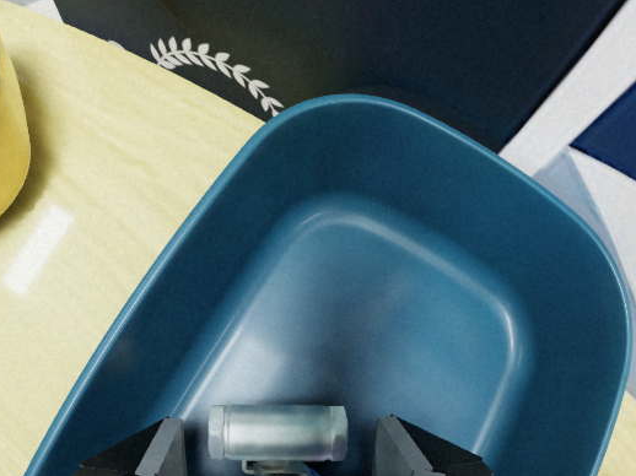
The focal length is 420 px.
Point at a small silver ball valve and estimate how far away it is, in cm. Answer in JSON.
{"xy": [268, 427], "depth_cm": 15.1}
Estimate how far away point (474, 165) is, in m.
0.14
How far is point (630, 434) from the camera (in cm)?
16.9
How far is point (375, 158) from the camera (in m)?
0.17
